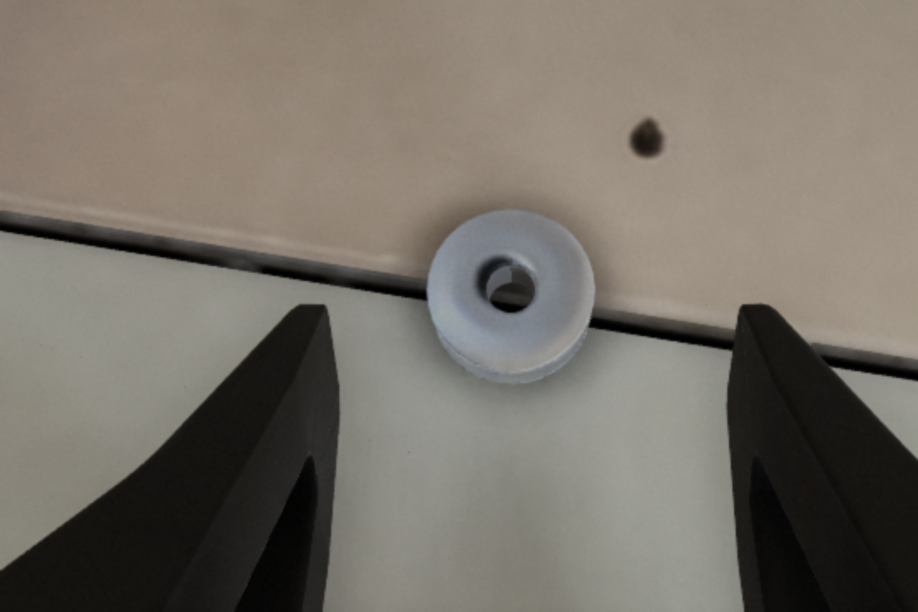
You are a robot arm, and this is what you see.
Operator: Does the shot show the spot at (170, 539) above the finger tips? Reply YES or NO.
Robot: NO
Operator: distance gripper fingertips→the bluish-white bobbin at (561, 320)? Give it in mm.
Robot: 30
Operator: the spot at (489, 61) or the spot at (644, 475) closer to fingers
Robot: spot at (644, 475)
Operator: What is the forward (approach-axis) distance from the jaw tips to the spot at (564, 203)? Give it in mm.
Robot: 45
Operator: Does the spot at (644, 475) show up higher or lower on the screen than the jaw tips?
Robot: lower
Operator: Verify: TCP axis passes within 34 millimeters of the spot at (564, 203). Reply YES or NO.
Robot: YES
